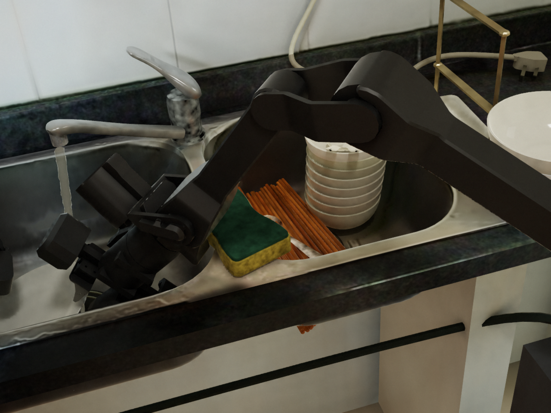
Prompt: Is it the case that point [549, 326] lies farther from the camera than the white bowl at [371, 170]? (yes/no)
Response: yes

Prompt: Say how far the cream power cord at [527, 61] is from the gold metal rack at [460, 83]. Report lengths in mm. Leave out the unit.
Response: 194

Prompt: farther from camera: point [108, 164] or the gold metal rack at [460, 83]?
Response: gold metal rack at [460, 83]

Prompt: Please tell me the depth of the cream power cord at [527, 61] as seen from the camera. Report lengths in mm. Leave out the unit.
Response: 1113

